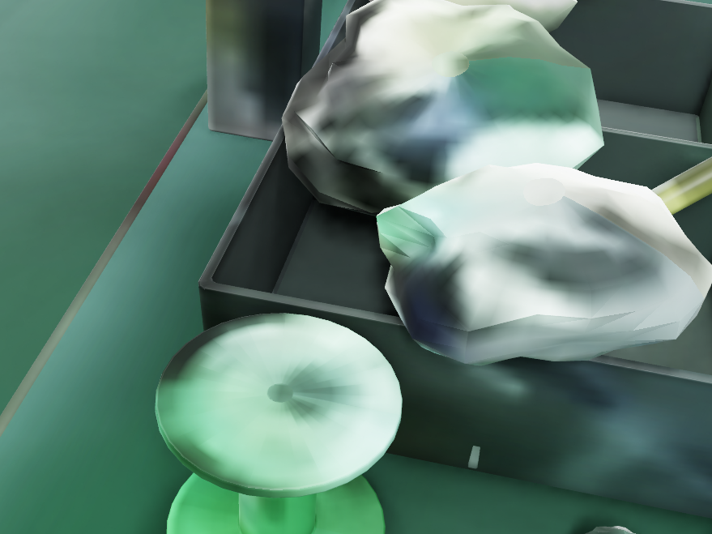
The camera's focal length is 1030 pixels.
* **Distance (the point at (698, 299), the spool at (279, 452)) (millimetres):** 129
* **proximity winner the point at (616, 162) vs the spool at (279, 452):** spool at (279, 452)
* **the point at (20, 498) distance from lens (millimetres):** 345
